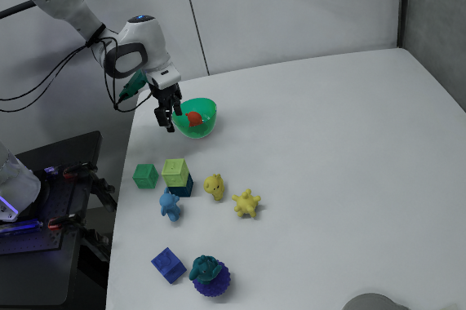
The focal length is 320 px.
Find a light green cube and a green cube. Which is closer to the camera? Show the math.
Light green cube: pixel (173, 177), depth ≈ 81.2 cm
Green cube: pixel (150, 174), depth ≈ 89.5 cm
Compare the depths: 81.2 < 89.5
Closer: light green cube
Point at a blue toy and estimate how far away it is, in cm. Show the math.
Position in the image: (171, 205)
Edge pixels: (168, 188), (170, 220)
Size in the image = √((170 - 168)² + (220 - 188)²) = 32 px
Real size ≈ 8.5 cm
Depth = focal length · real size / size in the image = 320 · 8.5 / 32 = 85.0 cm
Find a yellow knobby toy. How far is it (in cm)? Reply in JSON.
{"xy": [246, 199], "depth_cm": 77.8}
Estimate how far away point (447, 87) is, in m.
1.020
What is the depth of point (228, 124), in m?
1.066
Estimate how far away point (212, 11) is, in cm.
110.6
